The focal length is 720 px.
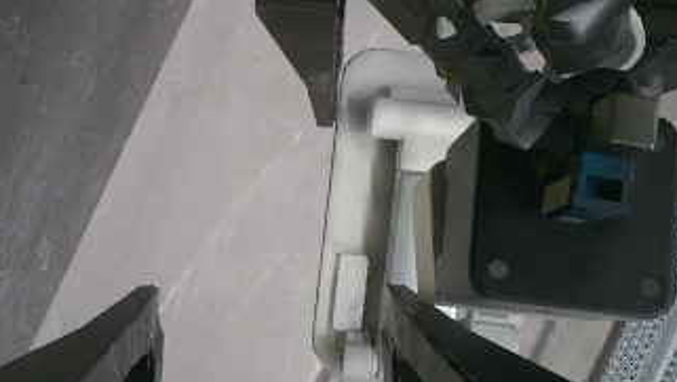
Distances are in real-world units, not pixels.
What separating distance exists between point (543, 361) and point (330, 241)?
1.190 ft

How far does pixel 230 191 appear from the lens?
1.849ft

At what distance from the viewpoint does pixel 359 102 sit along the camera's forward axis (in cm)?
24.2

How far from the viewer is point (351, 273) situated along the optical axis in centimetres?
24.1

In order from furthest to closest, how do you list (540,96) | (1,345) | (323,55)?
1. (1,345)
2. (323,55)
3. (540,96)

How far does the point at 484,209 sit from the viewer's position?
0.363 feet

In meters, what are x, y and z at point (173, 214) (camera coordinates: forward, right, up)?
(0.562, -0.131, -0.018)

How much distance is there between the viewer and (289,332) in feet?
1.84

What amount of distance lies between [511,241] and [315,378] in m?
0.47

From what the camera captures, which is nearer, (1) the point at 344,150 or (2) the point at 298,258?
(1) the point at 344,150

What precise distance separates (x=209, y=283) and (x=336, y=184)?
0.34 metres

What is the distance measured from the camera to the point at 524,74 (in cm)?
9.8

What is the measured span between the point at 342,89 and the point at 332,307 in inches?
2.89

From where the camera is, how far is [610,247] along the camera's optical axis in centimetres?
11.1

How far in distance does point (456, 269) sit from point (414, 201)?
0.04 metres

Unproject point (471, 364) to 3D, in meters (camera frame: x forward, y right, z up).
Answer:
(0.115, 0.021, -0.027)

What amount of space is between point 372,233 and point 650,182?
0.14m

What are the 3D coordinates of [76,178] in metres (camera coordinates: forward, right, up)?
(0.470, -0.176, 0.009)

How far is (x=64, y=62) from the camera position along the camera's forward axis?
388 mm

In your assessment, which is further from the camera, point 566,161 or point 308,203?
point 308,203

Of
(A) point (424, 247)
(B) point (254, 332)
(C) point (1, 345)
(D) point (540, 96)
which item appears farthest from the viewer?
(B) point (254, 332)

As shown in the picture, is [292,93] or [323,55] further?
[292,93]

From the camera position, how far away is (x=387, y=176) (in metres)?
0.24
